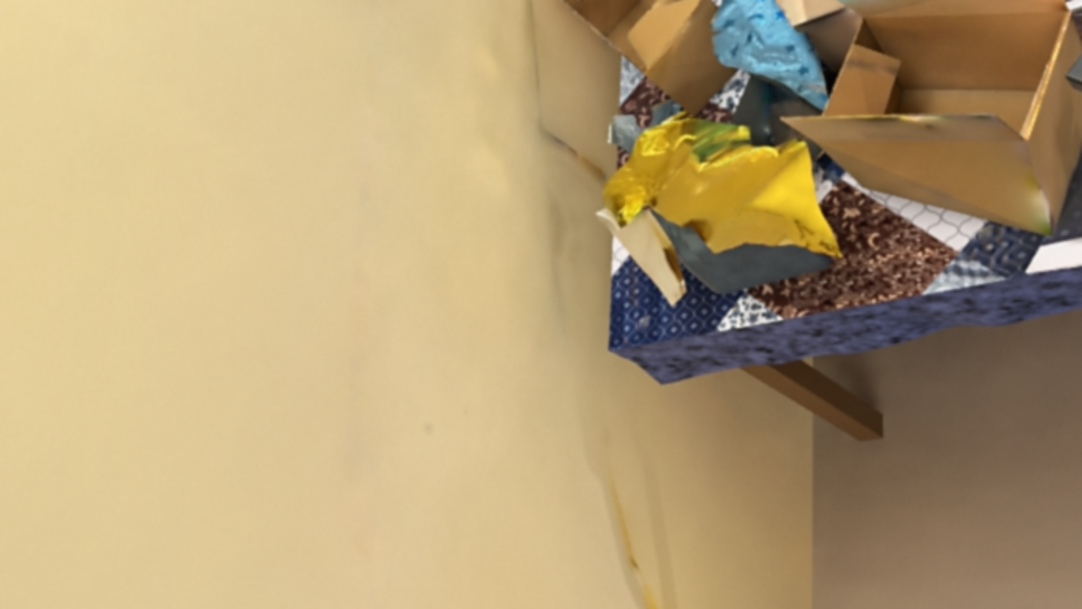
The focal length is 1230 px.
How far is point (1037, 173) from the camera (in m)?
1.461
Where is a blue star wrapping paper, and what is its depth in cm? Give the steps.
Position in the image: (754, 41)
Edges: (723, 64), (791, 25)
Size in the image = √((791 − 723)² + (64 − 25)²) = 78 px
Real size ≈ 11.2 cm
Distance from the camera = focal length × real size / size in the image = 1230 × 11.2 / 78 = 176.6 cm
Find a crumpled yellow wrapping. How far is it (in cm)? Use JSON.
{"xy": [678, 154], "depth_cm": 178.8}
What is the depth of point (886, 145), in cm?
154.1
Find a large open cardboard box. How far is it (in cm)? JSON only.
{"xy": [975, 81], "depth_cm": 162.8}
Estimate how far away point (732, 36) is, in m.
1.780
